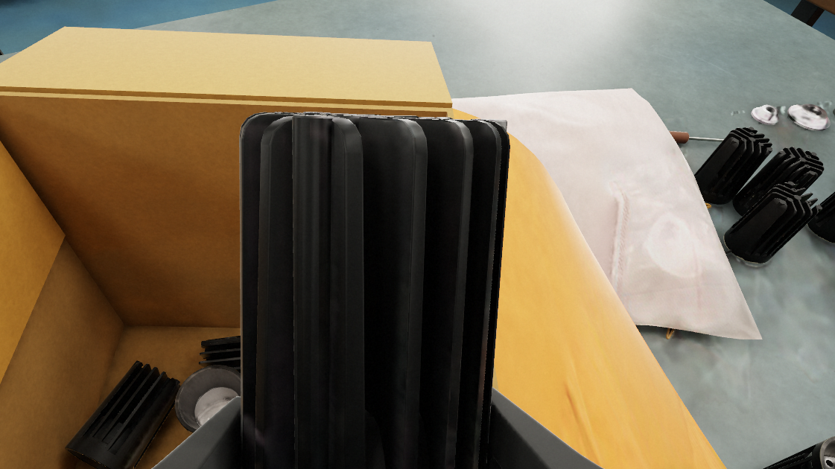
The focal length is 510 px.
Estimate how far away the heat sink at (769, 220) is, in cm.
49.0
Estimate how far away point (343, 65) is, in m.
0.309
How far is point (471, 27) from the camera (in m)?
0.787
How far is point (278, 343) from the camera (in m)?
0.077
